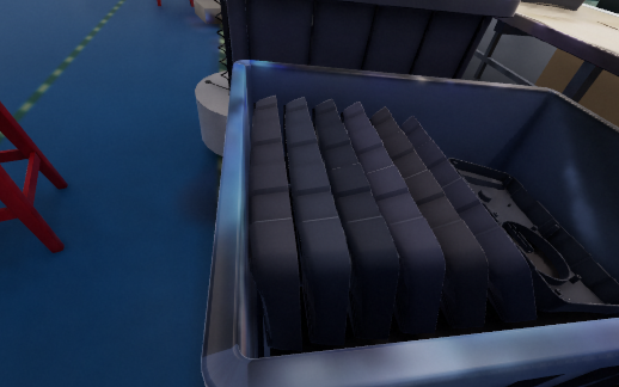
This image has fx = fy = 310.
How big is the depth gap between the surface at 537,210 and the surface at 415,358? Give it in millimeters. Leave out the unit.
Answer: 350
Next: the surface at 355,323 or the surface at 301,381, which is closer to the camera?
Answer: surface at 301,381
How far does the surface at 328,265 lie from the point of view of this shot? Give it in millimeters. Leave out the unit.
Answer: 217
